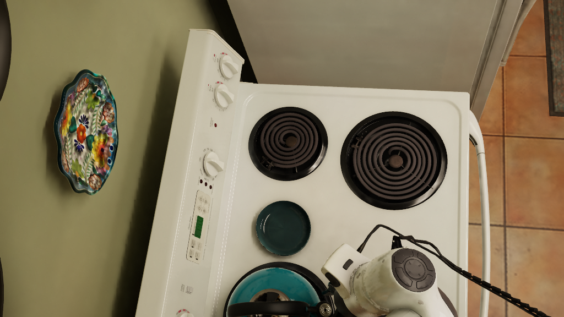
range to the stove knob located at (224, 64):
4.5 feet
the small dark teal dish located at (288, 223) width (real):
0.4 feet
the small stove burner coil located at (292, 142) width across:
0.5 feet
